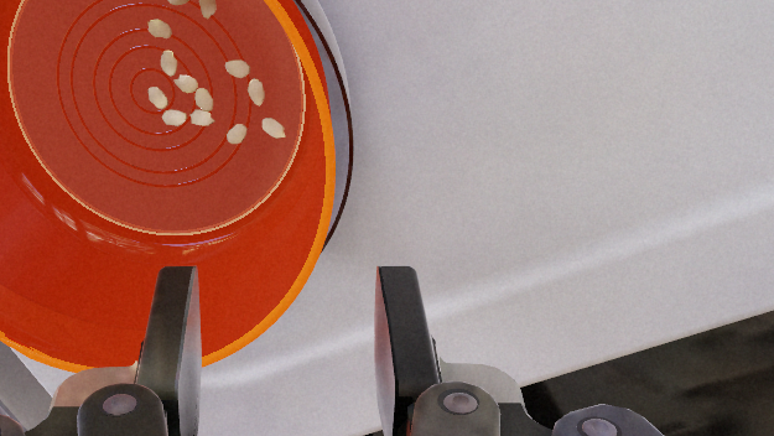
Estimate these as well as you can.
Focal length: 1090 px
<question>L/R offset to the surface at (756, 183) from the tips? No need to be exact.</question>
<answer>right: 13 cm</answer>
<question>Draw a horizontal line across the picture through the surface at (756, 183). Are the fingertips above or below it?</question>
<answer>below</answer>
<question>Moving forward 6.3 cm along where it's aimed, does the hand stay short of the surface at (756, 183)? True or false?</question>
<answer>true</answer>
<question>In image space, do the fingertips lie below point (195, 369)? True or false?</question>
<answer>false</answer>
